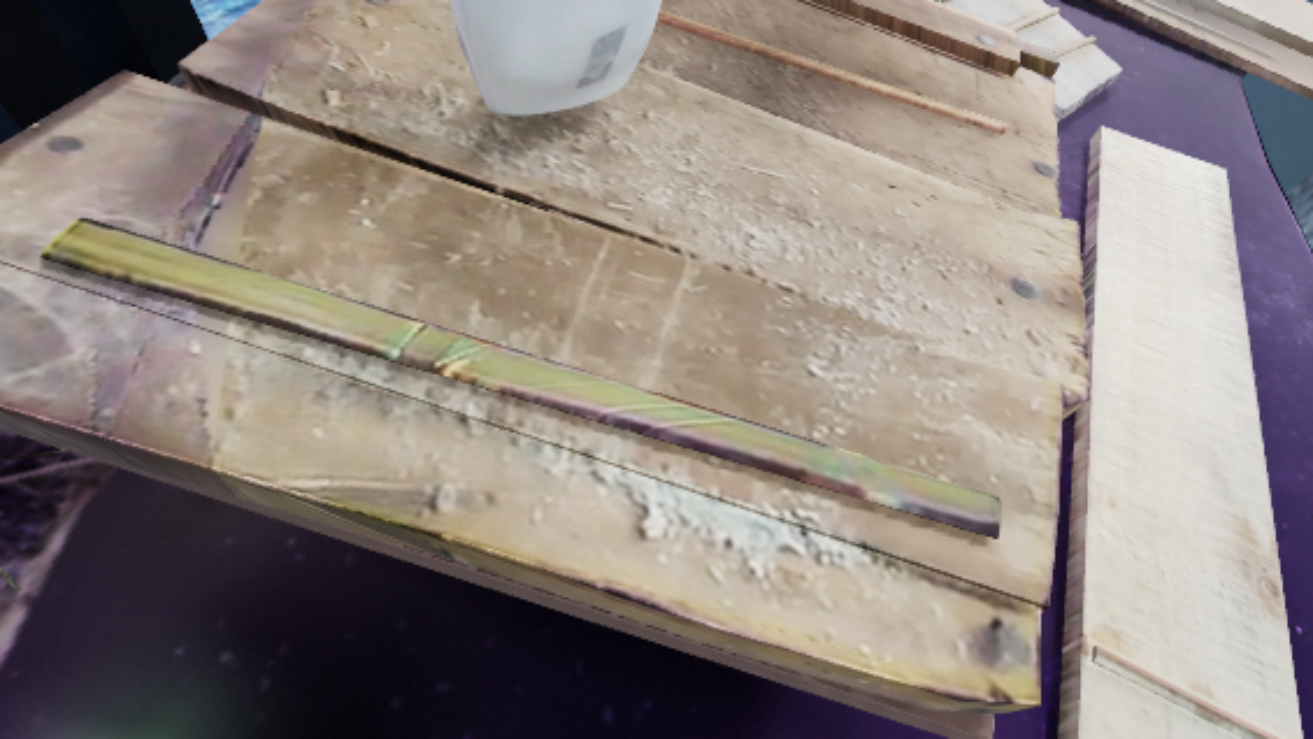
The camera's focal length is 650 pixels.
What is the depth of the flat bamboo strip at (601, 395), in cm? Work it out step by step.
True span: about 18.4 cm
Edges: (55, 235), (1001, 513)
Span in the image = sqrt((1001 - 55)^2 + (513 - 235)^2) = 986 px
Depth = focal length * true span / span in the image = 650 * 18.4 / 986 = 12.1 cm
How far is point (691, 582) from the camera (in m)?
0.111
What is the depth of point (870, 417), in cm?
13.5
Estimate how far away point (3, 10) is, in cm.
33.8
